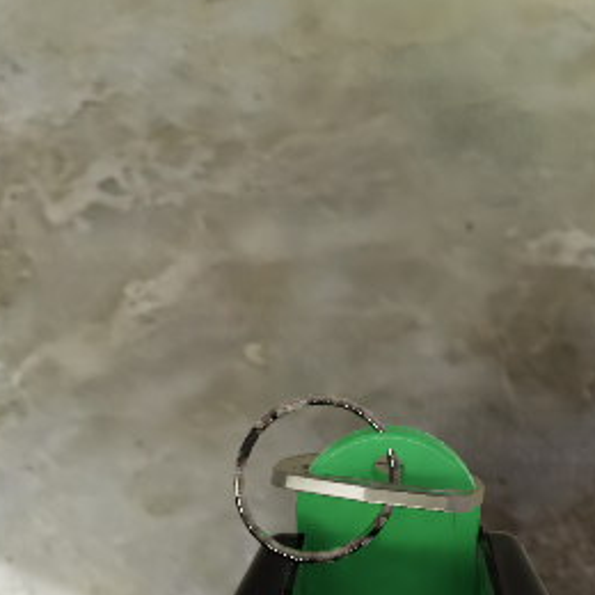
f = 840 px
Camera distance of the spot at column 387, row 586?
Options: 25 millimetres | 40 millimetres | 64 millimetres | 102 millimetres
102 millimetres
At what distance from the camera does the spot at column 216, row 371 appear?
Options: 160 millimetres | 271 millimetres
160 millimetres
Please report the distance between the lens and the spot at column 339, row 321.
Options: 159 millimetres | 349 millimetres | 766 millimetres | 1681 millimetres
159 millimetres
Next: the spot at column 458, row 518 or the spot at column 145, row 525, which is closer to the camera?
Options: the spot at column 145, row 525 | the spot at column 458, row 518
the spot at column 458, row 518
I need to know if the spot at column 229, row 223 is closer than 100 millimetres to the camera.
Options: No | Yes
No
Estimate, in the real 3D scene, the distance from the spot at column 229, row 223 to the spot at column 339, row 321.
28 millimetres
Depth of the spot at column 513, row 197 from the viewer?
Options: 100 millimetres | 158 millimetres | 249 millimetres
158 millimetres
Find the distance between the spot at column 513, row 197 and the spot at column 458, row 518.
Options: 78 millimetres | 53 millimetres
78 millimetres
